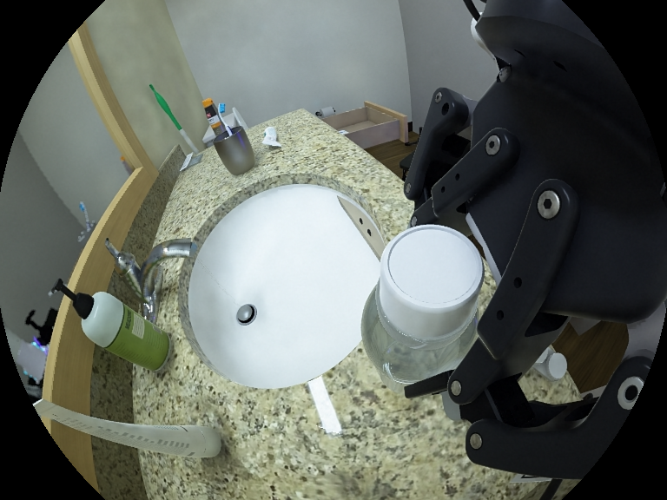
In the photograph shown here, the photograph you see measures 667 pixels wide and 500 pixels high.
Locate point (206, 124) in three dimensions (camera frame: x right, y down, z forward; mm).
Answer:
(-917, -905, 1339)

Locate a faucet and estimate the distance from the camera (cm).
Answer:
(149, 276), 27.7 cm

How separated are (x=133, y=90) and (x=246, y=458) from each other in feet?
3.235

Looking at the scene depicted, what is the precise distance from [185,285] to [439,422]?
16.61 inches

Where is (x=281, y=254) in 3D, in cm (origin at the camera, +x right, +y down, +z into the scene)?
(-11.5, 1.1, 51.1)

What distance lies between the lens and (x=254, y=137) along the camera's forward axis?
0.714 m

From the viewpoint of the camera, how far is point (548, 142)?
0.113 feet

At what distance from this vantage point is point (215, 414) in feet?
0.630

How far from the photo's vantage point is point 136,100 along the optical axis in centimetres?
46.3

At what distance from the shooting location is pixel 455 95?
0.073 metres

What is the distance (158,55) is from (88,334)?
133.4cm

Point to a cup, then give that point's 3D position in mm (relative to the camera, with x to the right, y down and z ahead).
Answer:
(230, 152), at (-238, -226, 472)

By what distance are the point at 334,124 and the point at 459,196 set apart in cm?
100.2

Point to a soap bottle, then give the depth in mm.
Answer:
[115,327], 172 mm

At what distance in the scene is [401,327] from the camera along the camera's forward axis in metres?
0.072

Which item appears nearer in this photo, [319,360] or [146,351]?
[146,351]

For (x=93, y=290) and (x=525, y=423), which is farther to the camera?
(x=93, y=290)

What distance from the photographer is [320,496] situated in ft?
0.413

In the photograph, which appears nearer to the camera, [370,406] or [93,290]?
[370,406]

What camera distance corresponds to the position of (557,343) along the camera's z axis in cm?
73.0
